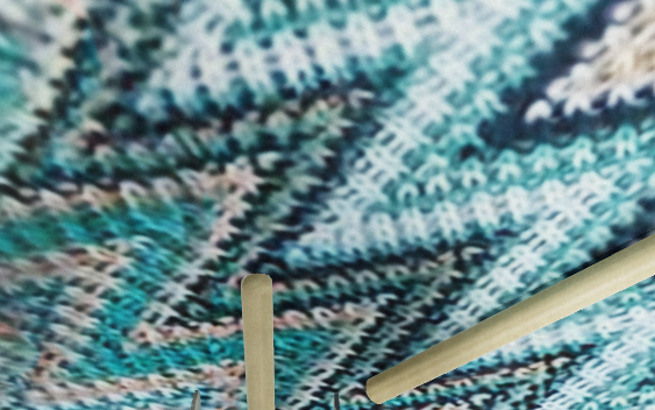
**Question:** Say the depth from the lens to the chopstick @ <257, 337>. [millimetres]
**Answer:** Roughly 137 mm

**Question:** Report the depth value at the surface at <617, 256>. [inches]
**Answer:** Roughly 5 in

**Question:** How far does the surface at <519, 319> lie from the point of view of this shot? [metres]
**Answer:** Roughly 0.14 m

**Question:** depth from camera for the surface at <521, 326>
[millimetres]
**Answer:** Roughly 138 mm

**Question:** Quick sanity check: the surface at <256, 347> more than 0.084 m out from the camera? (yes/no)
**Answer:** Yes

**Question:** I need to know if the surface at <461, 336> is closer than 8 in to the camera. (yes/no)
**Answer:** Yes

